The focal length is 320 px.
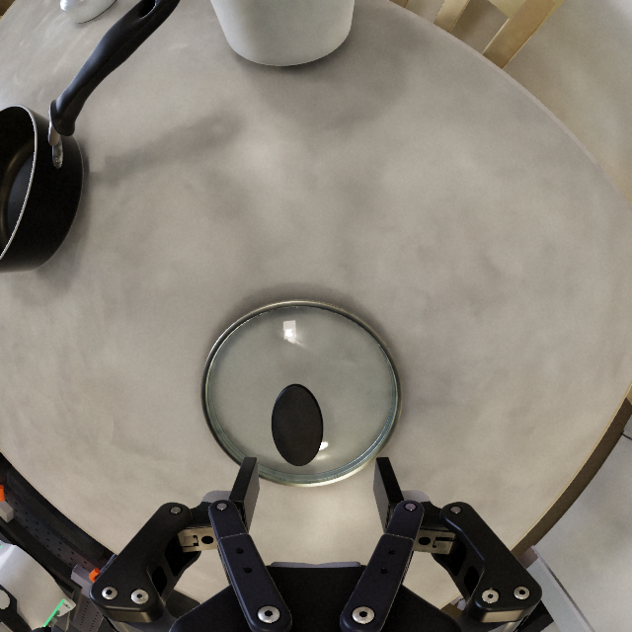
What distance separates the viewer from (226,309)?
0.847 feet

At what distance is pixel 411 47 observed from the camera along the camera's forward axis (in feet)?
0.742

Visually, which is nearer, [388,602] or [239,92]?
[388,602]

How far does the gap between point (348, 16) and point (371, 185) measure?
6.08 inches

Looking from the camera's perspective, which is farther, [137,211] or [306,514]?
[306,514]

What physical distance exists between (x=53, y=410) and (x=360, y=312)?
0.354 metres

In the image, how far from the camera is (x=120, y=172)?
243 mm

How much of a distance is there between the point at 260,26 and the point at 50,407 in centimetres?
42.6

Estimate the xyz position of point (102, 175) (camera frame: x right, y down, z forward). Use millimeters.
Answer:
(-206, -135, 243)

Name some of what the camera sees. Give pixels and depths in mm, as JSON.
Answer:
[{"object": "glass lid", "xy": [337, 377], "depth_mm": 236}, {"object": "black pot", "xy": [33, 216], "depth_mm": 183}]

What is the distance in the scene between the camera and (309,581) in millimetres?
78

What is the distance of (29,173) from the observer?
0.235 m

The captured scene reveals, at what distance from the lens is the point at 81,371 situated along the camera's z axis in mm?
267

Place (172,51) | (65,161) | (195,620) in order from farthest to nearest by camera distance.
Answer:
1. (172,51)
2. (65,161)
3. (195,620)

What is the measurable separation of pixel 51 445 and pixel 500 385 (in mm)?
506

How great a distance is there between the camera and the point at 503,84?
0.229m

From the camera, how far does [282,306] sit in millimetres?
243

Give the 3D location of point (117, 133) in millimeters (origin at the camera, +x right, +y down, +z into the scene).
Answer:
(-194, -177, 238)
